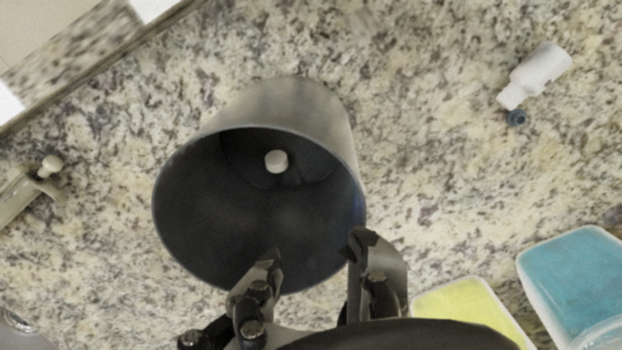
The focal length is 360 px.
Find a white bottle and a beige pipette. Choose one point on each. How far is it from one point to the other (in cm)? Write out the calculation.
White bottle: at (547, 61), depth ≈ 31.4 cm
Beige pipette: at (30, 185), depth ≈ 37.4 cm
Offset across the image ≈ 51.0 cm
Depth offset = 37.4 - 31.4 = 6.0 cm
Straight-line distance = √(offset across the image² + depth offset²) = √(51.0² + 6.0²) = 51.4 cm
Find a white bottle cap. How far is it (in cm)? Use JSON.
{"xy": [274, 161], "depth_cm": 36.2}
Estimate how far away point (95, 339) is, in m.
0.51
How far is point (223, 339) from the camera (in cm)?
14.6
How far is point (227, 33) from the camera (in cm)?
33.3
